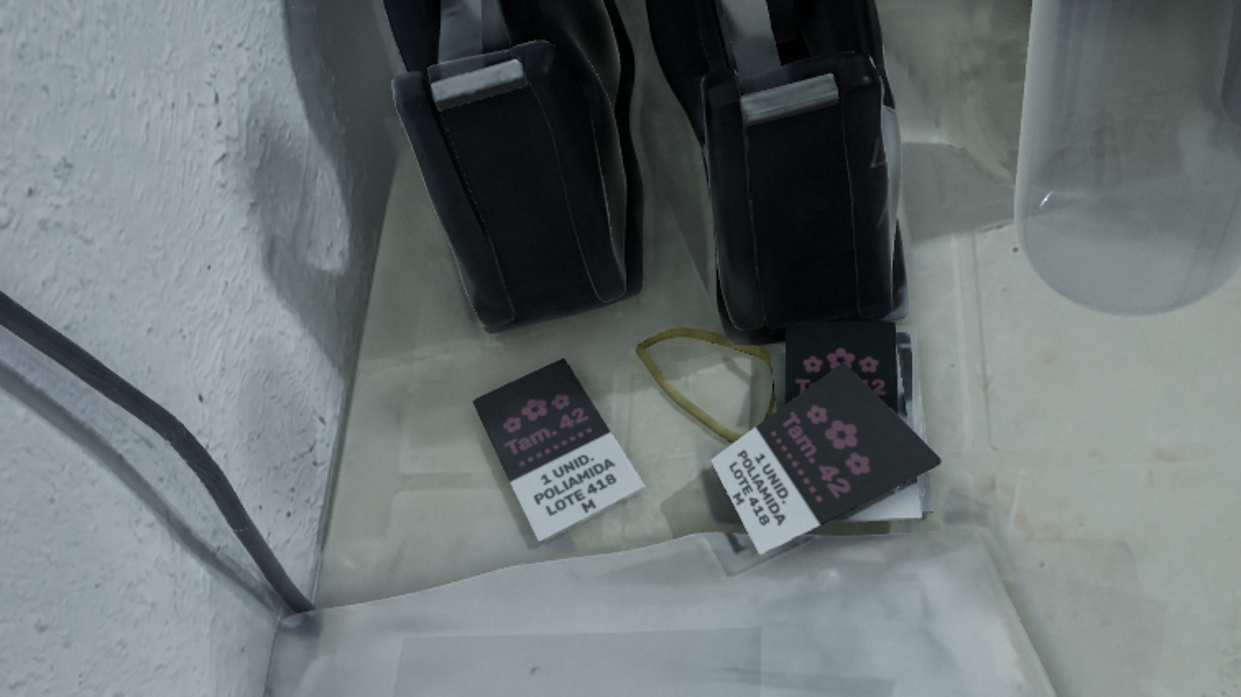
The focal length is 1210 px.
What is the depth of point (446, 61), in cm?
38.1
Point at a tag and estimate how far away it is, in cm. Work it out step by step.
Location: (827, 451)
Opposite edges: (729, 498), (893, 412)
Apparent size = √((893 - 729)² + (498 - 412)²) = 185 px
Physical size ≈ 6.2 cm
Distance from the camera = focal length × physical size / apparent size = 1210 × 6.2 / 185 = 40.6 cm
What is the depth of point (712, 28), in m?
0.445
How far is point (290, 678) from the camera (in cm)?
40.2
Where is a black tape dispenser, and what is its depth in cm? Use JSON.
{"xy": [558, 201], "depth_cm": 41.8}
